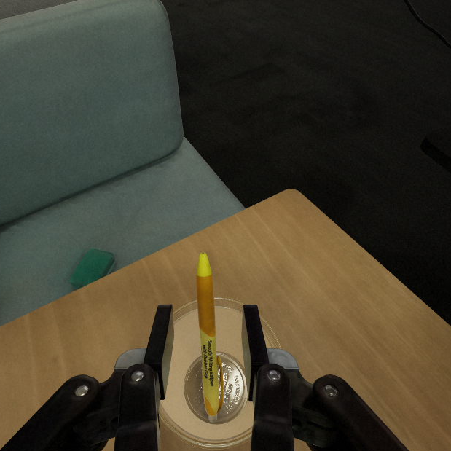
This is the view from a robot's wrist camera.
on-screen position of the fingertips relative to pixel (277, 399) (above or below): above
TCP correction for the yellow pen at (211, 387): 0.2 centimetres right, 9.8 centimetres down
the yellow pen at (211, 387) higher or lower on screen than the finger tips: lower
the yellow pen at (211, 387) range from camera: 23.1 centimetres
